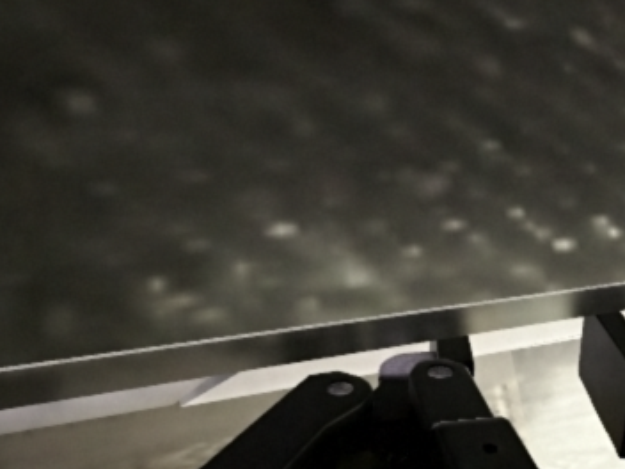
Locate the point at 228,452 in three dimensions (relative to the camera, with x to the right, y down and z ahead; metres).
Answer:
(-0.012, 0.033, 0.100)

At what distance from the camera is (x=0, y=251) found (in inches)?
1.52

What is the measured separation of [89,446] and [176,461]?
10.2 centimetres

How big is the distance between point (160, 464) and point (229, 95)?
863 millimetres

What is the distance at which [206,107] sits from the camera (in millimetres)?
44

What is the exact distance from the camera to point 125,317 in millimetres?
39

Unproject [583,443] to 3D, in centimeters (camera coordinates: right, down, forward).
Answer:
(42.9, 33.2, 97.3)

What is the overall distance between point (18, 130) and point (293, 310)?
0.74 inches

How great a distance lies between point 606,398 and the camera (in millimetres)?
137

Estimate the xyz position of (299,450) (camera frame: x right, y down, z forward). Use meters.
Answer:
(-0.002, 0.033, 0.099)

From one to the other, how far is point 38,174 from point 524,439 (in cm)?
102.4

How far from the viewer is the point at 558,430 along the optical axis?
3.179 ft

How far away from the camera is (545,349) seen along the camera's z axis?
100.2 cm

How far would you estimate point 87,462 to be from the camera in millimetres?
819

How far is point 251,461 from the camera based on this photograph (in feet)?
0.319

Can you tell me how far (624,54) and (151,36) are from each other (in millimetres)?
39

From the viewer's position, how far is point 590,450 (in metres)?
0.973
